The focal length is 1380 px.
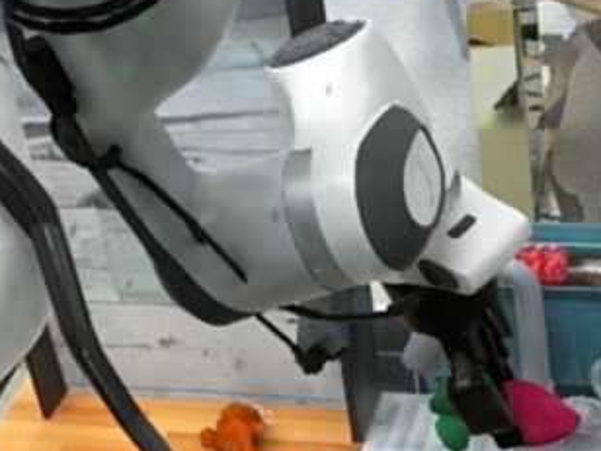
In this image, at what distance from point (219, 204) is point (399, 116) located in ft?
0.40

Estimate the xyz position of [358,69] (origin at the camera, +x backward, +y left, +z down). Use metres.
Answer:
(-0.874, -0.034, -0.096)

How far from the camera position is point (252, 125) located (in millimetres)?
1218

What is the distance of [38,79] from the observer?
0.71 metres

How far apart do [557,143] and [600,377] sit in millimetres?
1717

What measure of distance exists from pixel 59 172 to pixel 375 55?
1.649 ft

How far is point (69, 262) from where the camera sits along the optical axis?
39.9cm

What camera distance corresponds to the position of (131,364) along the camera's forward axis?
1412 mm

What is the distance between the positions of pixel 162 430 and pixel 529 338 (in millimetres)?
394

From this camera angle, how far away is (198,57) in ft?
2.29

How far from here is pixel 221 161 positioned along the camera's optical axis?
49.07 inches

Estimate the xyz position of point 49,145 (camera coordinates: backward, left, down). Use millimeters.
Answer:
(-1290, 235, -75)

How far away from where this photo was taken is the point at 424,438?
51.58 inches

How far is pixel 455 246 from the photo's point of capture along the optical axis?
0.92 meters

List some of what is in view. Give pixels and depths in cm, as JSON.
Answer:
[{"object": "orange toy", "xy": [240, 426], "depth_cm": 130.1}]
